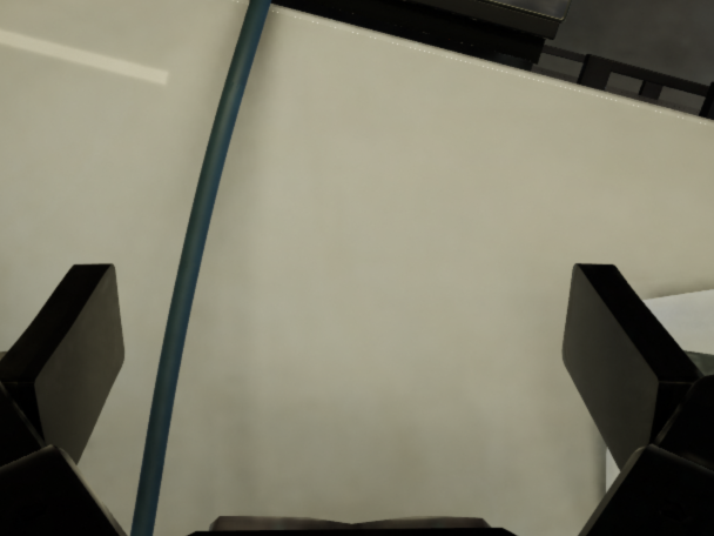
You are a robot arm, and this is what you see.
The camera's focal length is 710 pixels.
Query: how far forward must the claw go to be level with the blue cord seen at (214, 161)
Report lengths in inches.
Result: It's 5.4 in.
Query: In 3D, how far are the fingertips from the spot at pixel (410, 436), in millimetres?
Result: About 241 mm from the spot at pixel (410, 436).
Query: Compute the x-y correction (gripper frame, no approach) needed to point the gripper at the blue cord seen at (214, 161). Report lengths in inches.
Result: Aligning the claw with the blue cord seen at (214, 161) in the tool frame takes 1.9 in left and 0.8 in down.
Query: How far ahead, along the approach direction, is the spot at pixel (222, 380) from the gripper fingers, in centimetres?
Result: Approximately 16.5 cm.
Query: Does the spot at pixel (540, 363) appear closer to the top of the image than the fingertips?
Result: No.
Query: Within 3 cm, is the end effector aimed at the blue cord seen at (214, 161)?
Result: no
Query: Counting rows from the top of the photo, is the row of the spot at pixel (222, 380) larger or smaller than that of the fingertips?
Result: The row number is larger for the spot at pixel (222, 380).
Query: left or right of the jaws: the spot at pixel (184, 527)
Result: Left, judging by the image.
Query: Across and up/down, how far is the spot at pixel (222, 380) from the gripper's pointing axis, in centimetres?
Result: Aligning the claw with the spot at pixel (222, 380) in the gripper's own frame takes 5.5 cm left and 14.4 cm down.
